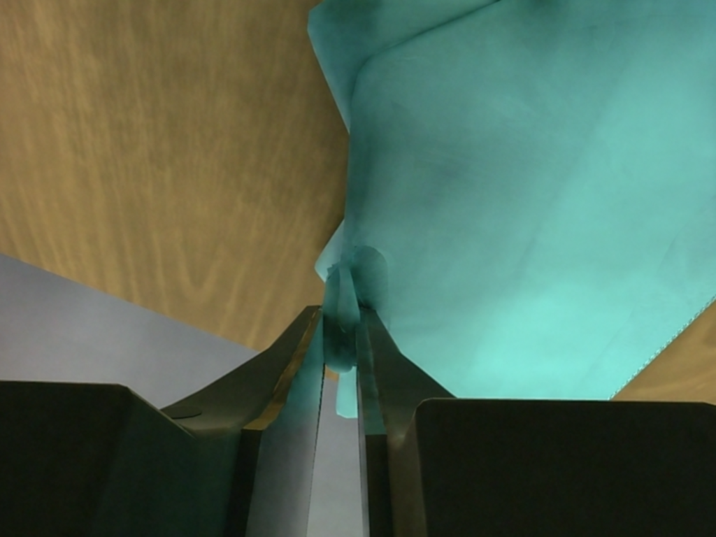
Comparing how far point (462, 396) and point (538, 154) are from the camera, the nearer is point (538, 154).
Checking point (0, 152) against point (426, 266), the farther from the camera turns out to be point (0, 152).
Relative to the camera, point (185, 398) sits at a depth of 84 mm.
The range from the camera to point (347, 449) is 294 mm.
